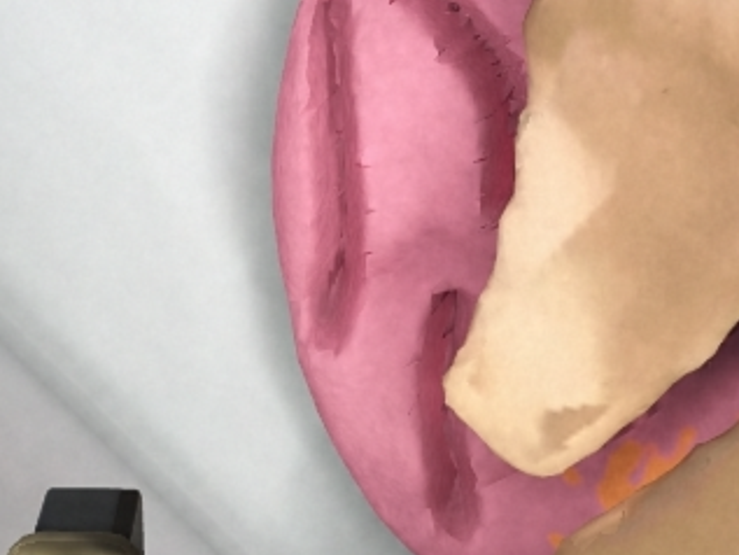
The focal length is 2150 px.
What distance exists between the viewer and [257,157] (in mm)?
383

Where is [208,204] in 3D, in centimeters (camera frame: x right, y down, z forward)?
(-2.9, -1.3, 38.7)

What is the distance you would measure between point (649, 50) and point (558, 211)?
29 mm

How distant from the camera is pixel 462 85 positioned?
349 mm

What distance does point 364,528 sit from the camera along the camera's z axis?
408 mm

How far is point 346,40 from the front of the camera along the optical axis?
1.165ft

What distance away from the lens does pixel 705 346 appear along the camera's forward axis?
13.07 inches

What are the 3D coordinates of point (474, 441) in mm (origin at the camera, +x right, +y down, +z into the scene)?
(18, 29, 375)

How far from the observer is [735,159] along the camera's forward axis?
321 millimetres

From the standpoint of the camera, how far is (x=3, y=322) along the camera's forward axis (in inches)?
15.60

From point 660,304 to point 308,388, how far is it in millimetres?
78

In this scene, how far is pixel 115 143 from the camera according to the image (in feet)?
1.259

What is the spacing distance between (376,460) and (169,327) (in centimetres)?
4.7

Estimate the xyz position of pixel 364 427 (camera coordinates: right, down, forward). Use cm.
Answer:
(-0.1, 2.6, 37.9)

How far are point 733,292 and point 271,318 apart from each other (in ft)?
0.325

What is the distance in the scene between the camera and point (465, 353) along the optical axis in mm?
343

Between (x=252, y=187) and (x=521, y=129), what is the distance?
0.071m
